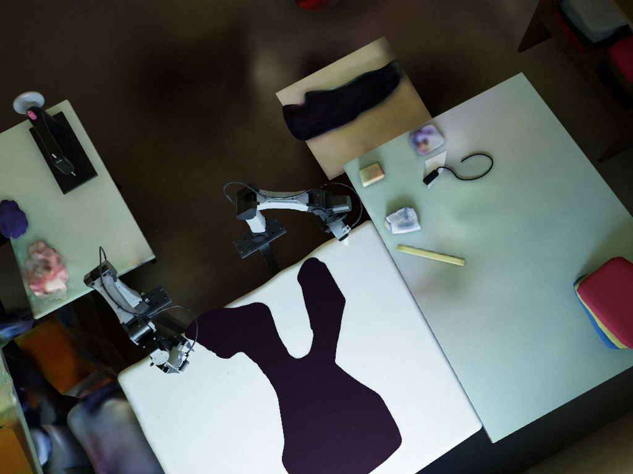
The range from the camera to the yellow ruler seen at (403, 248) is 2.56 m.
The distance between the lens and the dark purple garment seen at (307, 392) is 2.41 m.
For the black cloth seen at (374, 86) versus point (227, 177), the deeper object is point (227, 177).
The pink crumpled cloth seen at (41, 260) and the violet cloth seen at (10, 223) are 0.23 m apart.
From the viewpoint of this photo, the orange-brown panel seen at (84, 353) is 2.67 m away.
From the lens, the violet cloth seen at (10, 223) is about 2.72 m away.
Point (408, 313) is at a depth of 2.48 m.
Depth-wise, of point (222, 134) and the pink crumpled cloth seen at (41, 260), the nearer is the pink crumpled cloth seen at (41, 260).
